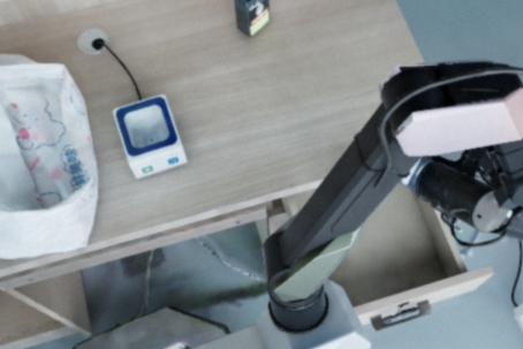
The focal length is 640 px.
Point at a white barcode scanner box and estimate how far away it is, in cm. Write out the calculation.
Pixel: (145, 139)
Edge pixels: (137, 101), (161, 171)
Size in pixels = √((161 − 137)² + (171 − 101)²) = 74 px
Real size ≈ 12.7 cm
Distance from the camera = focal length × real size ÷ size in pixels = 640 × 12.7 ÷ 74 = 109.8 cm
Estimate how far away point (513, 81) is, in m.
0.630
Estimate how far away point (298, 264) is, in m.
0.792
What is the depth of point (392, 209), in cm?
123.6
